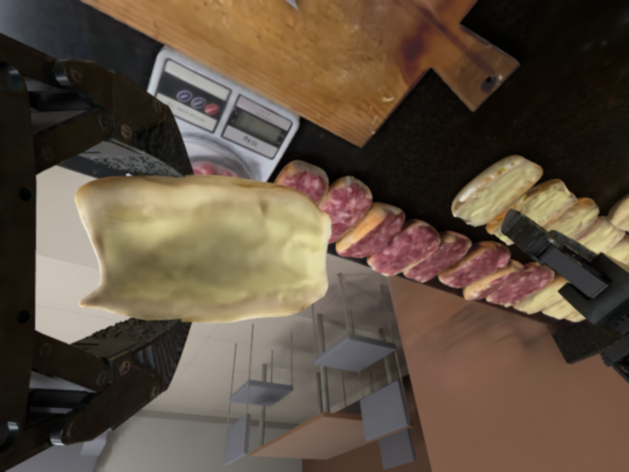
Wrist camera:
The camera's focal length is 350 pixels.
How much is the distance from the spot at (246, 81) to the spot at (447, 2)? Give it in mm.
207 mm
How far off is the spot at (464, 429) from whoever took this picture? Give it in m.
1.020 m
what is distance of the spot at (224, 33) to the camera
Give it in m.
0.329 m
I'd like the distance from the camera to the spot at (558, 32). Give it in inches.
14.4 in
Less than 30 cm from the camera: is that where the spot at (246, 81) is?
no
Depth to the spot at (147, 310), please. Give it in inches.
6.3 in
